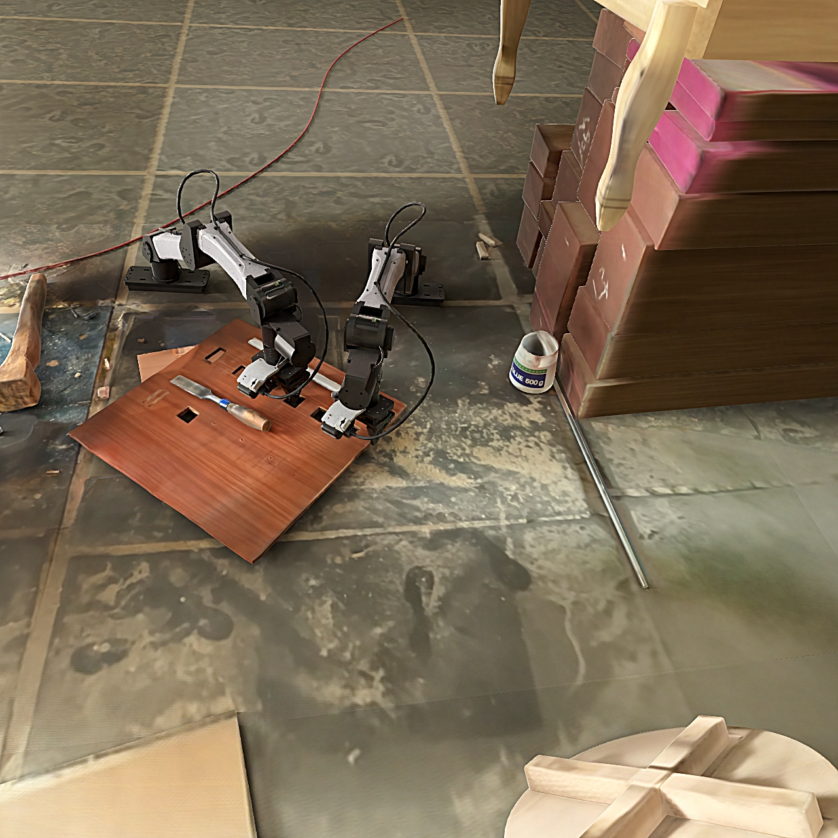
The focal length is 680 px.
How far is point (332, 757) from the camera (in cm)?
100.1
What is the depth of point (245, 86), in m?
2.602
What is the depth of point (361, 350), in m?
1.225
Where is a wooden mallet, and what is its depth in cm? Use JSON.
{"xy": [18, 362], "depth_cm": 140.8}
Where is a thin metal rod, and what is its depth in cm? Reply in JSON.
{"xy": [641, 576], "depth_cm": 124.1}
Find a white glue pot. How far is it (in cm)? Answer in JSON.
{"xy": [533, 359], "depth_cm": 149.1}
